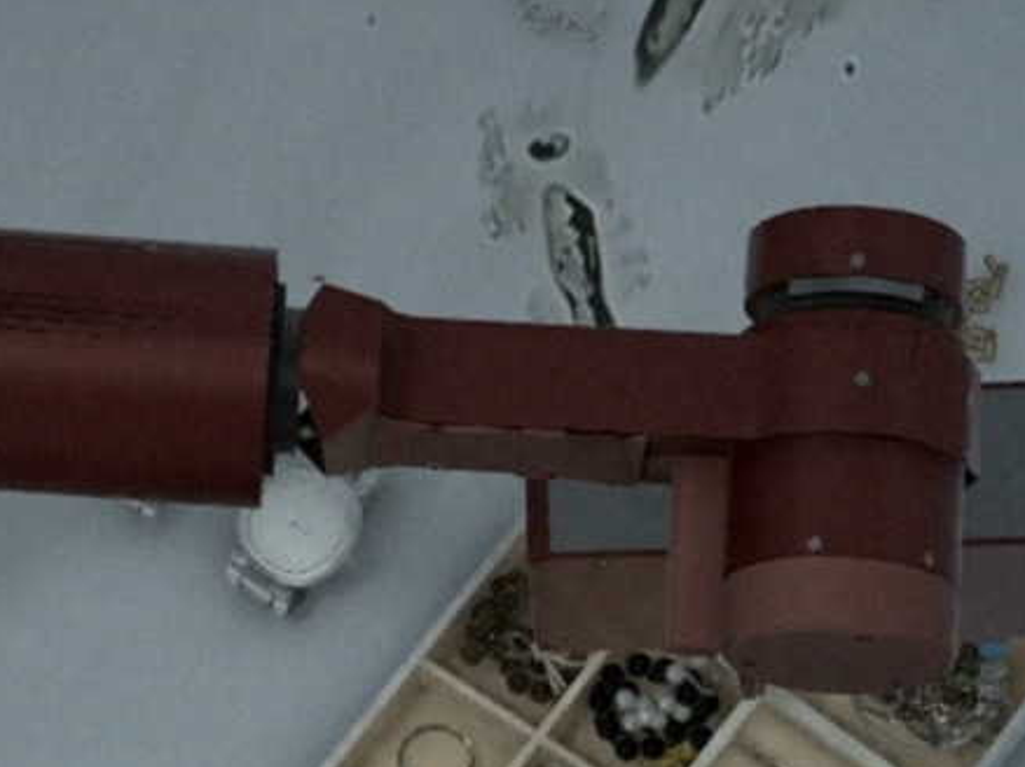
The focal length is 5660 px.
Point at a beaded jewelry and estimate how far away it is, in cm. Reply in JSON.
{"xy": [691, 686], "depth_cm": 162.1}
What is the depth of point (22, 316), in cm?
125.9
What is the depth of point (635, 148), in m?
1.692
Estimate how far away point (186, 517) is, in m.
1.660
